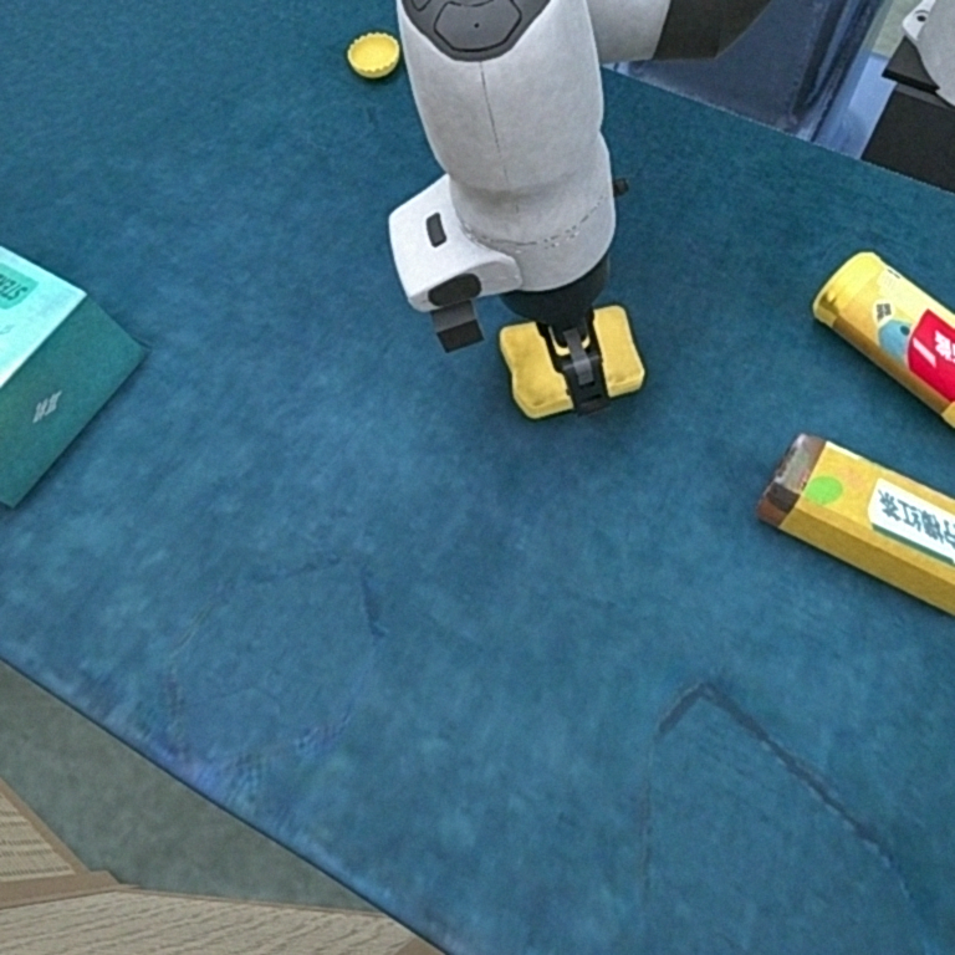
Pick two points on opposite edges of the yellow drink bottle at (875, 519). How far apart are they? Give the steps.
Physical span ≈ 7.0 cm
Endpoints: (853, 565), (898, 474)
Apparent span = √((898 − 853)² + (565 − 474)²) = 102 px
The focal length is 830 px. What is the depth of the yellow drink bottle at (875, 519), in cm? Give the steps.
Distance = focal length × physical span ÷ apparent span = 830 × 7.0 ÷ 102 = 57.0 cm
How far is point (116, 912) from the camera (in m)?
0.96
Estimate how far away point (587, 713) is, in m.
0.56
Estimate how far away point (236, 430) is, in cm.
66.6
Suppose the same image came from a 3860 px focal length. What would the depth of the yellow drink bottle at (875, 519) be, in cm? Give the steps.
Distance = focal length × physical span ÷ apparent span = 3860 × 7.0 ÷ 102 = 264.9 cm
